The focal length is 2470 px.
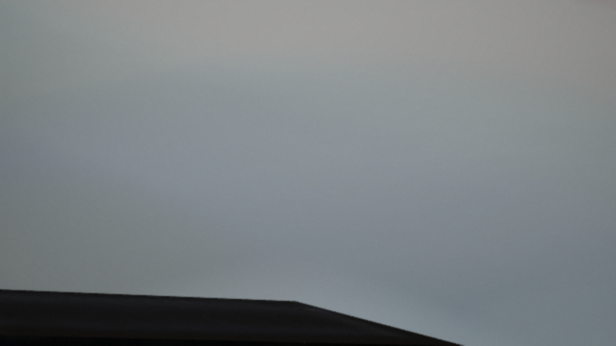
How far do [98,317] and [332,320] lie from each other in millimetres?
60

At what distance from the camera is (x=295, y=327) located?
580 millimetres

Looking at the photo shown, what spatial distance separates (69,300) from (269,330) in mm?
64

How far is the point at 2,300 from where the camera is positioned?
0.62 m

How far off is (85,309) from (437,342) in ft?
0.32

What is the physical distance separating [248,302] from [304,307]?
1.6cm

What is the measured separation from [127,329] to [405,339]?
7.1cm

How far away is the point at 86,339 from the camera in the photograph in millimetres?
588

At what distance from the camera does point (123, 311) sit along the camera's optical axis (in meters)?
0.60

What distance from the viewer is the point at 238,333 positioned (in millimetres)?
580

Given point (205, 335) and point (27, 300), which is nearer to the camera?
point (205, 335)

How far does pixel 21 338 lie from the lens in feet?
1.95

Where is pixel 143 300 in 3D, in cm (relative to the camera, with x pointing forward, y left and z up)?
(61.2, 4.1, -3.2)

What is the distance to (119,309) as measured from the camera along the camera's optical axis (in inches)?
23.88

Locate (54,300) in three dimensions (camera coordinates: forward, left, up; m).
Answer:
(0.620, 0.064, -0.032)

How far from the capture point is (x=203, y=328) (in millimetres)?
586

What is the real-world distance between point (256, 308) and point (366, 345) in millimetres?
43

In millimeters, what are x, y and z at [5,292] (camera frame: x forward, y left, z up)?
(630, 77, -31)

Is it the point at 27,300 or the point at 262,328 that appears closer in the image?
the point at 262,328

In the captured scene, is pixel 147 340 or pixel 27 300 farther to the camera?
pixel 27 300

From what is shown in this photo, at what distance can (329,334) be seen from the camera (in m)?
0.57
